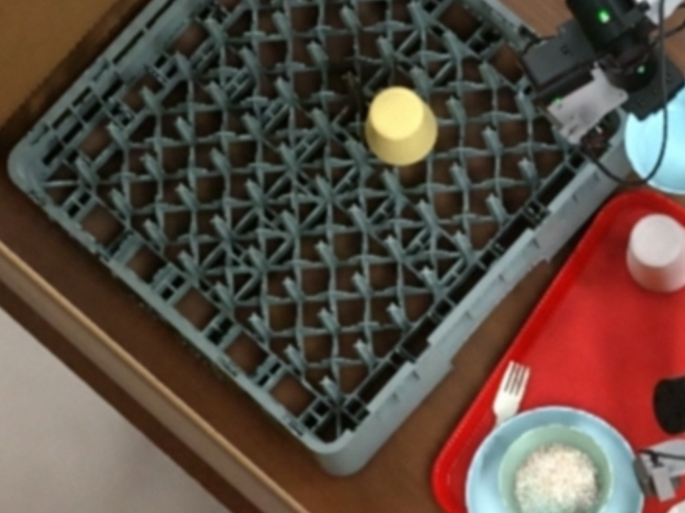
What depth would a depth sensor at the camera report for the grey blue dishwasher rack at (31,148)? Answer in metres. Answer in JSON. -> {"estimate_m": 4.59}
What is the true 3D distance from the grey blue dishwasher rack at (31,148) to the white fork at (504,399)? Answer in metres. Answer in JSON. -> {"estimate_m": 0.58}
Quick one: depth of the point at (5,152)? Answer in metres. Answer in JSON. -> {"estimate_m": 4.68}
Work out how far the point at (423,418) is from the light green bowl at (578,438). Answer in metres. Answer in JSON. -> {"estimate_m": 0.18}
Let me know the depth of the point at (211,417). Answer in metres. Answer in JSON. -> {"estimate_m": 4.58}
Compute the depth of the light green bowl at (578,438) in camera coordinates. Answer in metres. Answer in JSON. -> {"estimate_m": 4.47}
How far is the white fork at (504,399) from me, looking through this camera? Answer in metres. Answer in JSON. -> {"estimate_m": 4.52}
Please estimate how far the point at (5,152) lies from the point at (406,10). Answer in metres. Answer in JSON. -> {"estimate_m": 0.47}
